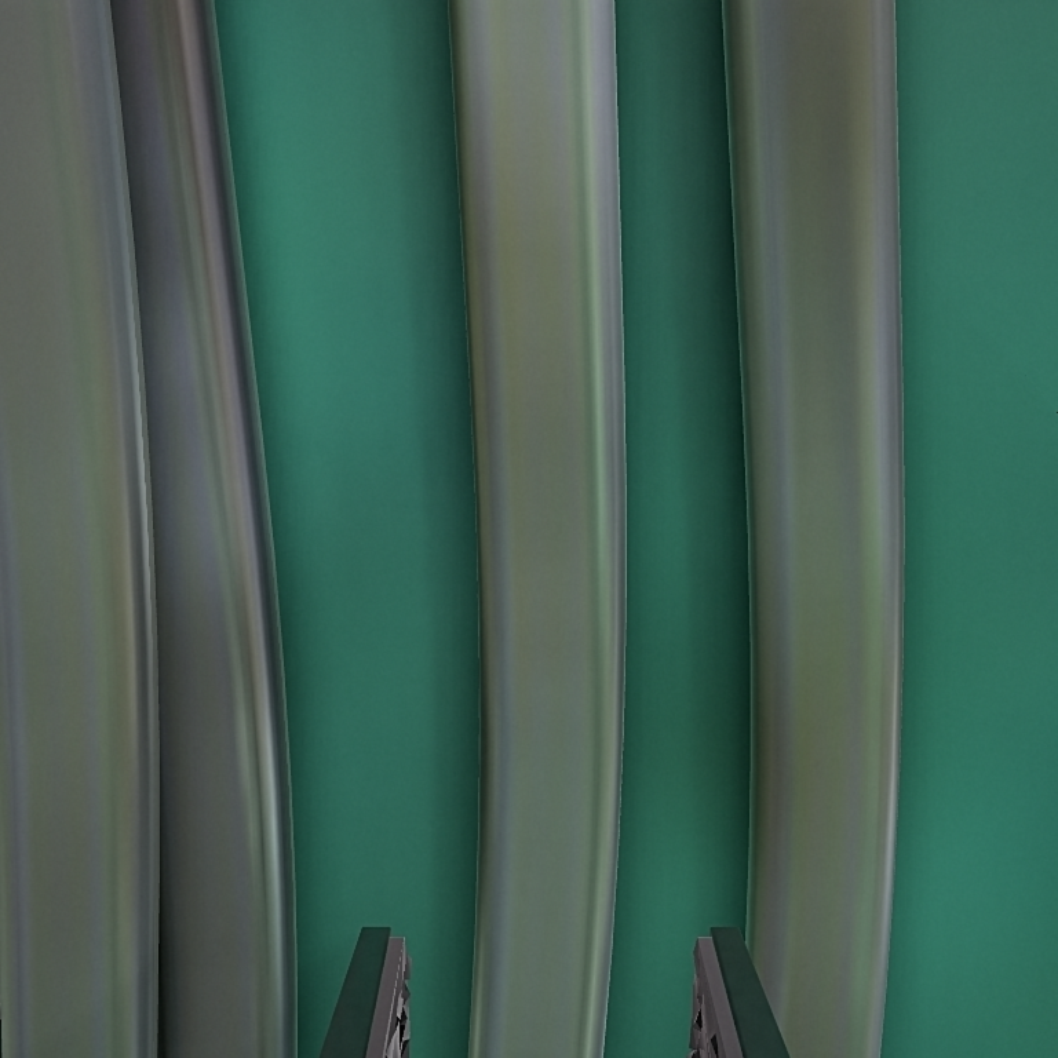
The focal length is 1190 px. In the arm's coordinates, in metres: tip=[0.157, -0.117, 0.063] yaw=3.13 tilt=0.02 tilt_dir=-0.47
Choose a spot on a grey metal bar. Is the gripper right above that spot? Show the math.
Grey metal bar: pixel (565, 513)
Going straight down, the gripper lands at: (549, 800)
Error right in the picture ≈ 0.002 m
Error up in the picture ≈ 0.057 m
Picture right, in the arm's axes = (cos(yaw), sin(yaw)) = (cos(3.13), sin(3.13)) = (-1.000, 0.012)
Picture up, in the arm's axes = (-sin(yaw), cos(yaw)) = (-0.012, -1.000)
Move = error right × picture right + error up × picture up = 0.002 × (-1.000, 0.012) + 0.057 × (-0.012, -1.000) = (-0.003, -0.057) m
New position = tip + move = (0.157, -0.117) + (-0.003, -0.057) = (0.154, -0.174) m
Length of the move = √((-0.003)² + (-0.057)²) = 0.057 m
Lined up (within 0.02 m)? 0.057 ≥ 0.02, so no
